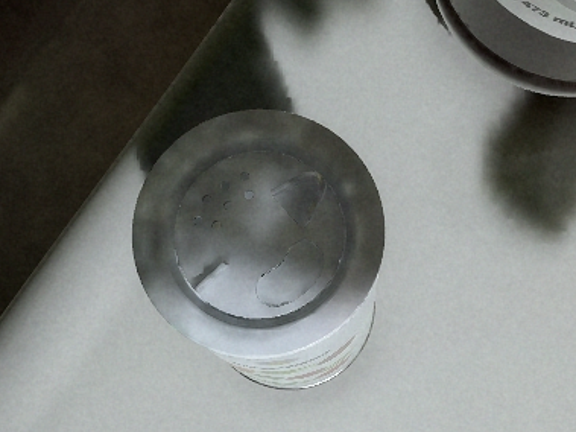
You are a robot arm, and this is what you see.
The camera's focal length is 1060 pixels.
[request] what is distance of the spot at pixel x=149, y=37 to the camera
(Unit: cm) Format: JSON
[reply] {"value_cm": 123.3}
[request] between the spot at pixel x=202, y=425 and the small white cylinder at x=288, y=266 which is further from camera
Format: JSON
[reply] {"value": "spot at pixel x=202, y=425"}
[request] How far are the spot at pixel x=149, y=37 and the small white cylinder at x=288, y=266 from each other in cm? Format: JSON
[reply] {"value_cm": 109.4}
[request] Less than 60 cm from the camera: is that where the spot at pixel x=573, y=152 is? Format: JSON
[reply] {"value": true}
